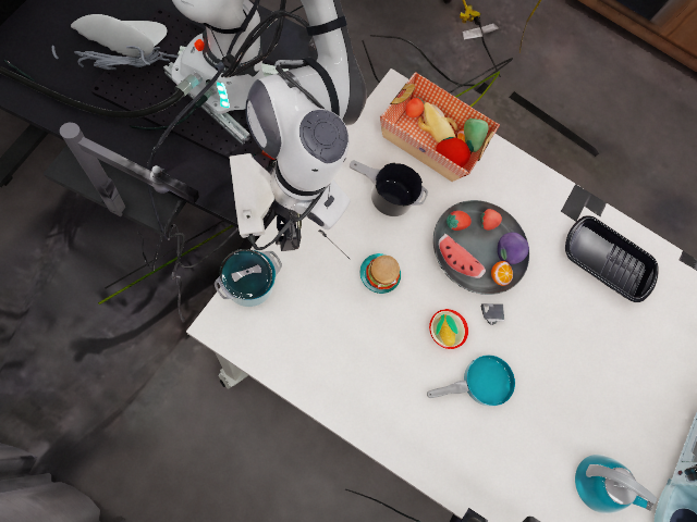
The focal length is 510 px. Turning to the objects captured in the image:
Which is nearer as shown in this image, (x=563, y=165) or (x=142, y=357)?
(x=142, y=357)

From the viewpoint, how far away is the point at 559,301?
128.9 centimetres

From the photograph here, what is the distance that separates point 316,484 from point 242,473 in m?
0.255

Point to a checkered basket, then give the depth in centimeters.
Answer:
(405,124), 138.5 centimeters

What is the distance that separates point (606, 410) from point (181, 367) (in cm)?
134.7

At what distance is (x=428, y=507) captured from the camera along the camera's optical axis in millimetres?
1793

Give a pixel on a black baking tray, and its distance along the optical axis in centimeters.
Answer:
(623,264), 135.3 centimeters

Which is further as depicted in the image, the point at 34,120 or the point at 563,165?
the point at 563,165

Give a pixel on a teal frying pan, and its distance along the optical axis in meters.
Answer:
(489,383), 1.186 meters

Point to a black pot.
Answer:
[400, 182]

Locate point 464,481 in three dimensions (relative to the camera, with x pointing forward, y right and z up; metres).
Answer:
(1.109, 0.250, -0.475)

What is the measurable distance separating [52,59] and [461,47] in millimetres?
1883

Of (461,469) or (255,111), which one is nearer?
(255,111)

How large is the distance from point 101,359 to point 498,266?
4.526 feet

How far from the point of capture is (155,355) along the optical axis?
182.4 cm

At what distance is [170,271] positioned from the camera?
1.933 metres

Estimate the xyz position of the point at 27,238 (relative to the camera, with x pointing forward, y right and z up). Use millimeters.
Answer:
(1893, -1180, 82)

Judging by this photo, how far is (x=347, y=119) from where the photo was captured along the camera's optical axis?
0.771m

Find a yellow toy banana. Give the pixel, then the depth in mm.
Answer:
[441,133], 1340 mm

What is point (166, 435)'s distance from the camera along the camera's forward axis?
1743mm

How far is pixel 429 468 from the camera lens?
3.629ft

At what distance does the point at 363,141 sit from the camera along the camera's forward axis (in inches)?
53.33

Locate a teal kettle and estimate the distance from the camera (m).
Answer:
[590,474], 1.095 m
